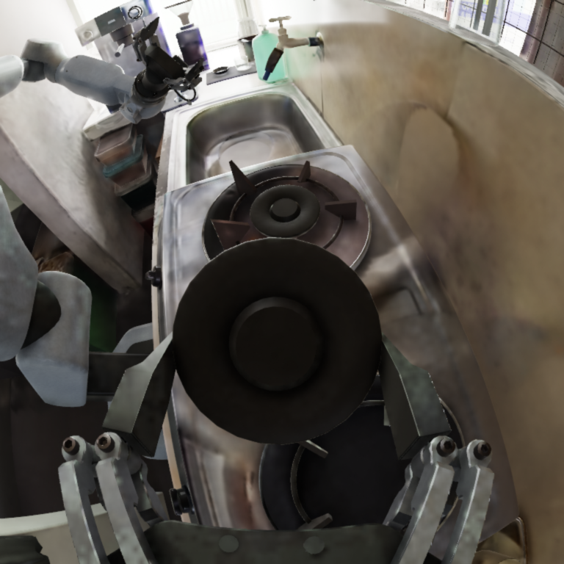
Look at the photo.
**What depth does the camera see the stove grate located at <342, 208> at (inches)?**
13.0 inches.

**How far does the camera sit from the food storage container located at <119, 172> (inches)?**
43.4 inches.

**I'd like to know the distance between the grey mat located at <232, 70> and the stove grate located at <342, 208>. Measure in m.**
1.046 metres.

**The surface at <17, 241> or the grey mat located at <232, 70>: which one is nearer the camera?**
The surface at <17, 241>.

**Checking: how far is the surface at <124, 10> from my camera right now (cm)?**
60.6 centimetres.

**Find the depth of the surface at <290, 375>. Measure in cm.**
10.8 centimetres.

